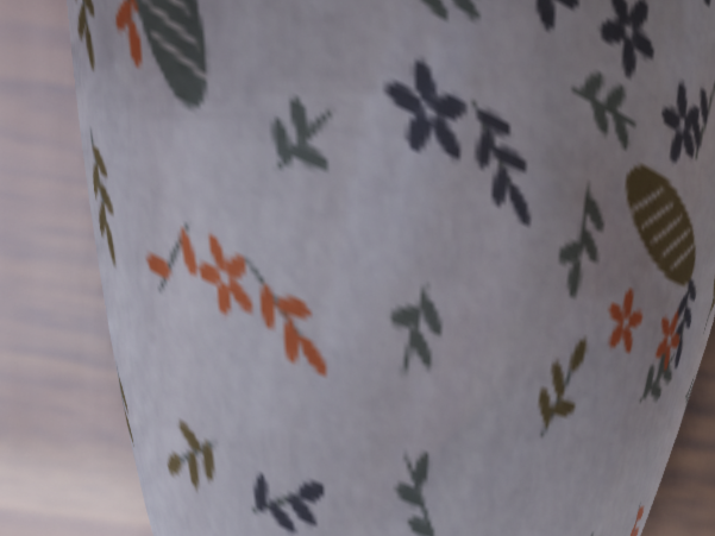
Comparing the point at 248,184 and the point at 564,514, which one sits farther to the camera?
the point at 564,514

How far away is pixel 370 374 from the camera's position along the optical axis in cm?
5.8

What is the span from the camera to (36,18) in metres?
0.098

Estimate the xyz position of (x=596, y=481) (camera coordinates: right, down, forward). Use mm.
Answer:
(22, 20, 76)

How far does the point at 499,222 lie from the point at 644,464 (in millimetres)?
37

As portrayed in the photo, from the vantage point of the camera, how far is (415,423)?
0.199ft

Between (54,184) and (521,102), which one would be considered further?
(54,184)

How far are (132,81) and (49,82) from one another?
2.14 inches

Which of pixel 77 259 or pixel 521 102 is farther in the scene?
pixel 77 259

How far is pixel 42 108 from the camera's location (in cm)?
10.0

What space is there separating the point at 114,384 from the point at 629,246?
0.220 feet

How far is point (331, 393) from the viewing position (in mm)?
57

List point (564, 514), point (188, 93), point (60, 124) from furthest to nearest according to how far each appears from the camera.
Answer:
point (60, 124)
point (564, 514)
point (188, 93)

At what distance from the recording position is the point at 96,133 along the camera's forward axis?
52 mm

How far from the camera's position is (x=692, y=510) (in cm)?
10.7

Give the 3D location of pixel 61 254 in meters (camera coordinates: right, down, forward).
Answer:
(-0.037, -0.002, 0.102)

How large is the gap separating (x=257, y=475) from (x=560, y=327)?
2.8cm

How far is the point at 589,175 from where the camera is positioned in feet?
0.215

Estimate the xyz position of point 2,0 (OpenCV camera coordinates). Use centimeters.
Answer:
(-4.3, -3.2, 9.8)

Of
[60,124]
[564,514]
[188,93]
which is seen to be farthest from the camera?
[60,124]

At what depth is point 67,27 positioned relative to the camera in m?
0.098
